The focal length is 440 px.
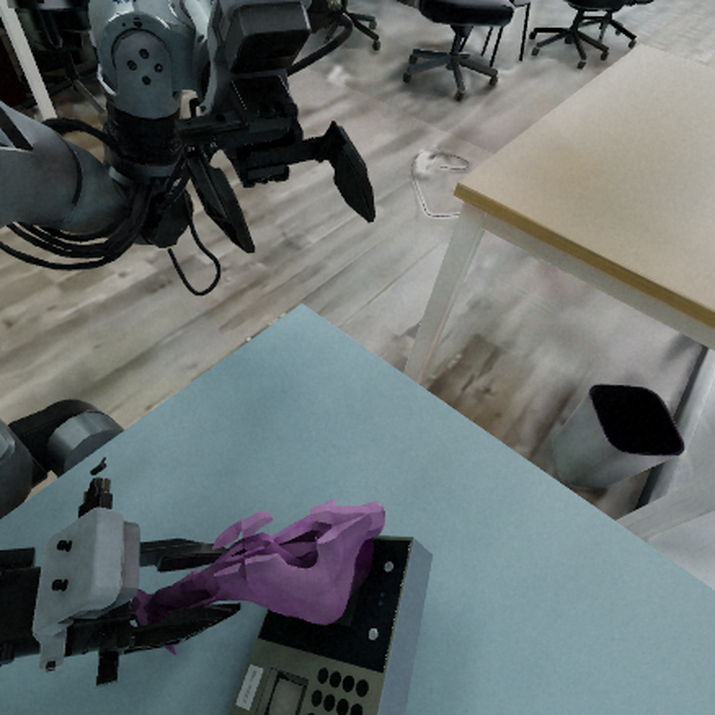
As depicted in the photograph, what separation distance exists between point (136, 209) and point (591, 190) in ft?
2.861

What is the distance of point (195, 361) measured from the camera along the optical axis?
56.80 inches

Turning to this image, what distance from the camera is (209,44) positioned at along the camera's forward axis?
0.894 feet

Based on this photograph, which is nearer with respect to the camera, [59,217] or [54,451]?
[59,217]

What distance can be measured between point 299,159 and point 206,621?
33.3 cm

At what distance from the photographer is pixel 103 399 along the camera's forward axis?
1.305 meters

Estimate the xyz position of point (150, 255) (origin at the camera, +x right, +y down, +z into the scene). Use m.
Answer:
(-0.835, -0.400, 1.739)

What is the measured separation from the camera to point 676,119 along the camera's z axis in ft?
3.933

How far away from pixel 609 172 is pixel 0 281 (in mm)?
1915

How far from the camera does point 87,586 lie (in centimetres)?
19.4

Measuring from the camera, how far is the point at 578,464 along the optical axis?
1.273 meters

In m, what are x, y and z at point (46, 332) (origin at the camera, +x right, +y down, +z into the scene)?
(-1.060, -0.081, 1.434)

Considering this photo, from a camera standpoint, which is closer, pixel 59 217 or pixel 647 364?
pixel 59 217

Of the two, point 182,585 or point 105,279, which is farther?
point 105,279

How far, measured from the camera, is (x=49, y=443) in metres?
0.501

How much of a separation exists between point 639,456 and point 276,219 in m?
1.628

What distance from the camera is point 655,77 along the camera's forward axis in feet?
4.514

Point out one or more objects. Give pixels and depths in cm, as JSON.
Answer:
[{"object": "grey waste bin", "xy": [630, 431], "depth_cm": 134.6}, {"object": "purple cloth", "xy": [309, 560], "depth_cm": 28.2}]
